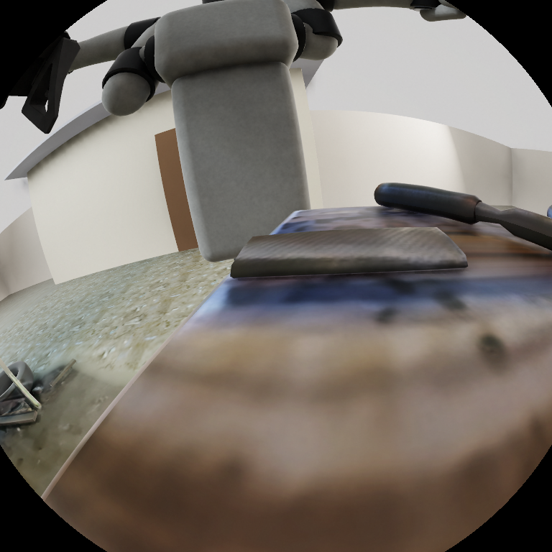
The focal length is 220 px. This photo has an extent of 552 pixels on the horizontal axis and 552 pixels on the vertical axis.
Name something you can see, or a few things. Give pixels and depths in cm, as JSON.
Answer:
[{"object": "dark handled chisel", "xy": [463, 207], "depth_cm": 10.5}, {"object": "curved grey-brown sheet", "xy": [433, 250], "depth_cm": 6.6}]

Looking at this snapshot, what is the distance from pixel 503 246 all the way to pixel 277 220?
0.255 m

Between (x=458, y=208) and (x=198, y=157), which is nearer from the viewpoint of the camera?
(x=458, y=208)

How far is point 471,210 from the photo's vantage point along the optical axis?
0.101m

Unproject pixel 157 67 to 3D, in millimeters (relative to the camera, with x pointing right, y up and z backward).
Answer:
(-154, 271, -169)

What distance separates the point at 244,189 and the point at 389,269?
243 mm

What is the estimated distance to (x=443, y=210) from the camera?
4.85 inches

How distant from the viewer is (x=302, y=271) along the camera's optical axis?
74mm

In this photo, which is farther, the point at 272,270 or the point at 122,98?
the point at 122,98

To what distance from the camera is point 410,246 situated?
71 millimetres

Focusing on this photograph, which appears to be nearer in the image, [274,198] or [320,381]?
[320,381]

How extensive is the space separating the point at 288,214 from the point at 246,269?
22.6cm

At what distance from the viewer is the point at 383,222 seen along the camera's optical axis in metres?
0.138

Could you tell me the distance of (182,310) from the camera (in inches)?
63.50

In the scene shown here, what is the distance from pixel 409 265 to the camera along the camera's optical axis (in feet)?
0.213

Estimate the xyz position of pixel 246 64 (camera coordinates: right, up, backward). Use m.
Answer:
(-0.039, 0.283, -0.201)

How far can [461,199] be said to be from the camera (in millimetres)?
107

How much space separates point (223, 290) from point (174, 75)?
31.2 centimetres
